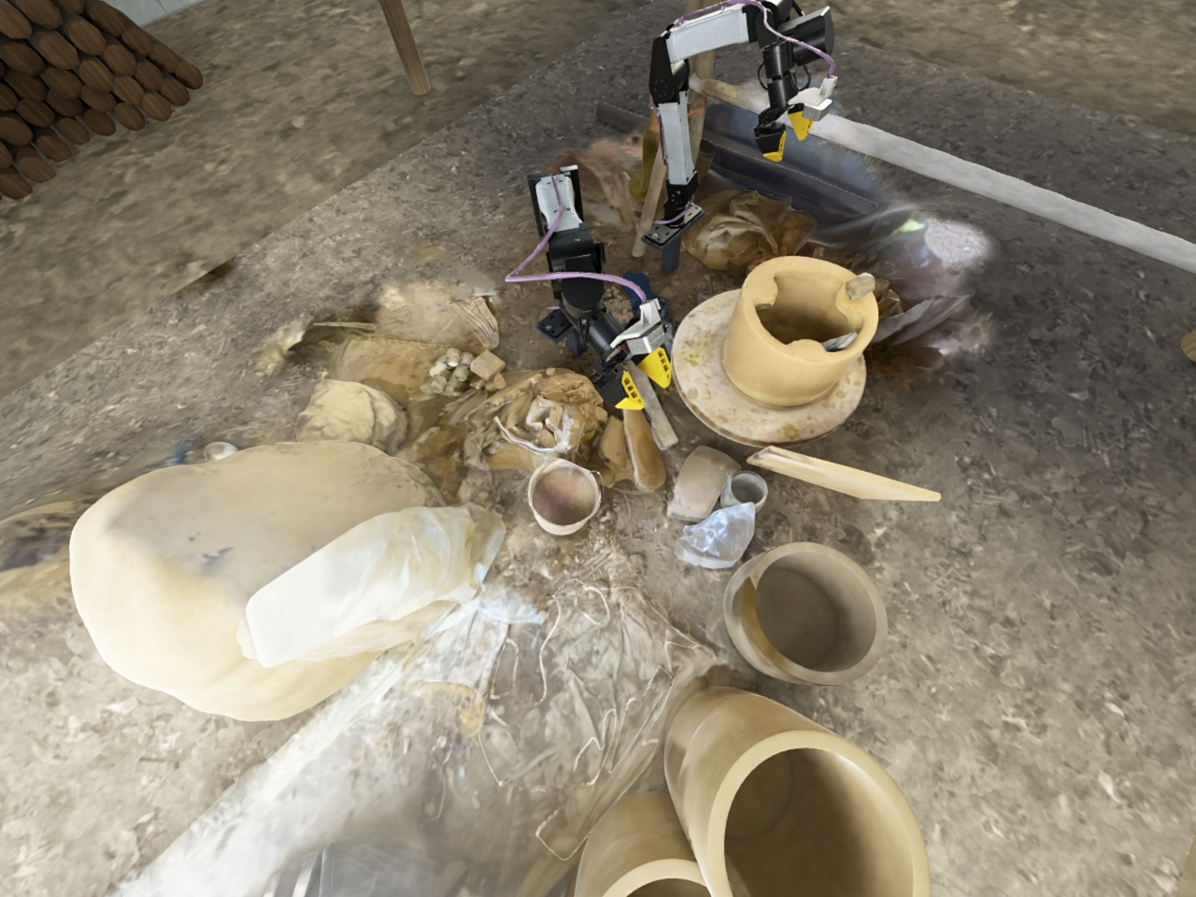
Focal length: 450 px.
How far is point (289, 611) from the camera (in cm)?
74.4
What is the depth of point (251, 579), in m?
0.753
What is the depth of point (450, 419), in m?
1.268
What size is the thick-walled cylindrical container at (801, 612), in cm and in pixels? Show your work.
Actual size ≈ 25.8 cm
Edge pixels: (805, 541), (805, 684)
Size in pixels = 684 − 541 = 143 px
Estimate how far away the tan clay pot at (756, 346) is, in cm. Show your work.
Actual size ≈ 32.1 cm
Edge pixels: (776, 404), (824, 260)
Size in pixels = √((824 − 776)² + (404 − 260)²) = 152 px
Depth = focal length × actual size / size in pixels = 450 × 32.1 / 152 = 95.0 cm
